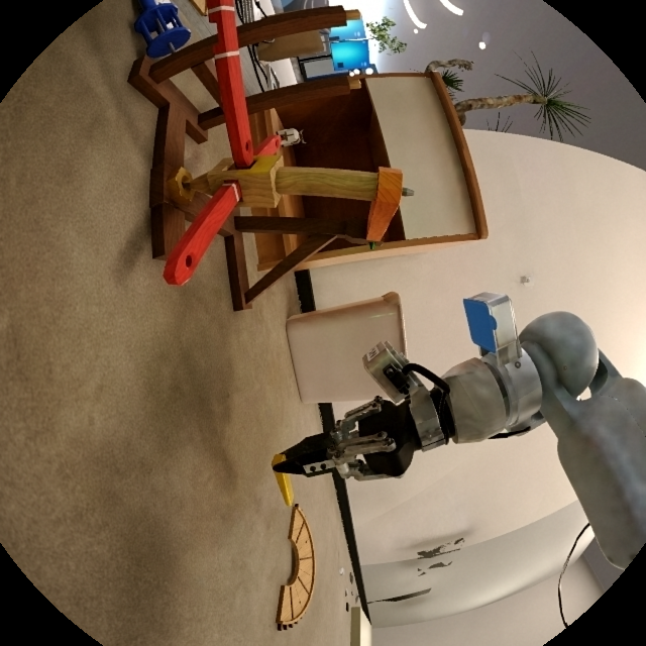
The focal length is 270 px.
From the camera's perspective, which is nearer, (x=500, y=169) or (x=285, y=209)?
(x=285, y=209)

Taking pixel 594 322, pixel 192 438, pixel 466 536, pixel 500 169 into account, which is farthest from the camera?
pixel 466 536

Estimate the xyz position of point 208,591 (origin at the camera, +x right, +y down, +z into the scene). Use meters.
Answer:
(-0.110, 0.259, 0.148)

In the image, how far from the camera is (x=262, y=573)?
254 millimetres

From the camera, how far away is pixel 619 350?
0.758 m

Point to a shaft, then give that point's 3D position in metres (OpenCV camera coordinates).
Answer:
(335, 182), at (0.010, -0.106, 0.184)

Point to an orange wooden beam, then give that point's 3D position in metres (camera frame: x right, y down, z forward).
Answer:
(382, 220), at (0.055, -0.096, 0.235)

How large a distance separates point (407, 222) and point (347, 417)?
1.194ft

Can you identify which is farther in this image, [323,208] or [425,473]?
[425,473]

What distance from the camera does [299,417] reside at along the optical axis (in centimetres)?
63.0

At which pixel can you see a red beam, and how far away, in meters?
[239, 134], 0.158 meters

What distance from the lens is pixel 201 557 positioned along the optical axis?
16.5 centimetres

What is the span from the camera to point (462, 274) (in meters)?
0.796

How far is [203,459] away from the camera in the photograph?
0.226 m

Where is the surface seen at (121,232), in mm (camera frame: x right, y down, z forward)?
(-157, -70, 160)

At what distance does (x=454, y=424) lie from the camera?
19.2 cm

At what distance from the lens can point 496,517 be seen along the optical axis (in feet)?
3.207

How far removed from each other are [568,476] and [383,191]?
29.4cm

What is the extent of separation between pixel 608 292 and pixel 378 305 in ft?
3.896

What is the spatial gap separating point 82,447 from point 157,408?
0.082 metres
